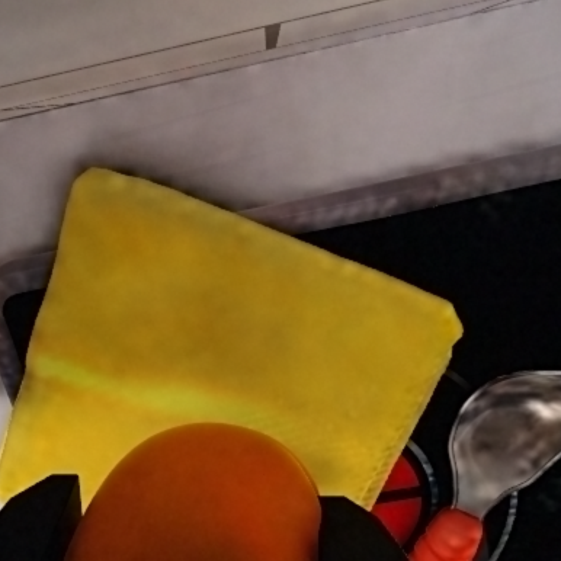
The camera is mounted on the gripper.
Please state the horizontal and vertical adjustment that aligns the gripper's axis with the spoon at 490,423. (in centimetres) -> 7.4 to the right and 1.2 down
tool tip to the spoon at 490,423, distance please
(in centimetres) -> 8.8
